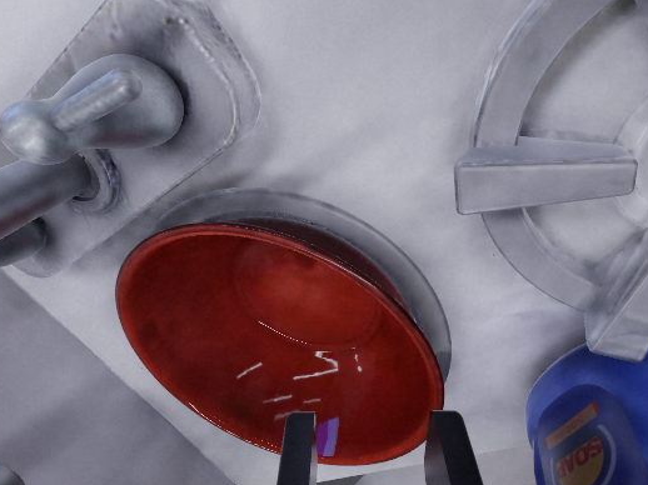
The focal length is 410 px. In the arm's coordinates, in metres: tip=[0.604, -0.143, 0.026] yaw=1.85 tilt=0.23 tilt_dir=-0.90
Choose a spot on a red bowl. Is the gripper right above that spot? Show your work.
Red bowl: at (223, 293)
Spot straight below the gripper: (402, 249)
Offset right in the picture ≈ -0.103 m
Offset up in the picture ≈ -0.063 m
Picture right, in the arm's axes = (cos(yaw), sin(yaw)) = (cos(1.85), sin(1.85)) = (-0.276, 0.961)
Picture up, in the arm's axes = (-sin(yaw), cos(yaw)) = (-0.961, -0.276)
Move = offset right × picture right + offset up × picture up = -0.103 × (-0.276, 0.961) + (-0.063) × (-0.961, -0.276) = (0.089, -0.082) m
Goal = tip + move = (0.604, -0.143) + (0.089, -0.082) = (0.693, -0.225) m
Distance to move = √(0.089² + (-0.082)²) = 0.121 m
Lined up (within 0.02 m)? 0.121 ≥ 0.02, so no
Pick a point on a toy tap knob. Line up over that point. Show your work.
Toy tap knob: at (140, 98)
Spot straight below the gripper: (402, 249)
Offset right in the picture ≈ -0.078 m
Offset up in the picture ≈ 0.065 m
Picture right, in the arm's axes = (cos(yaw), sin(yaw)) = (cos(1.85), sin(1.85)) = (-0.276, 0.961)
Picture up, in the arm's axes = (-sin(yaw), cos(yaw)) = (-0.961, -0.276)
Move = offset right × picture right + offset up × picture up = -0.078 × (-0.276, 0.961) + 0.065 × (-0.961, -0.276) = (-0.041, -0.093) m
Goal = tip + move = (0.604, -0.143) + (-0.041, -0.093) = (0.563, -0.236) m
Distance to move = √((-0.041)² + (-0.093)²) = 0.102 m
Lined up before moving (within 0.02 m)? 0.102 ≥ 0.02, so no
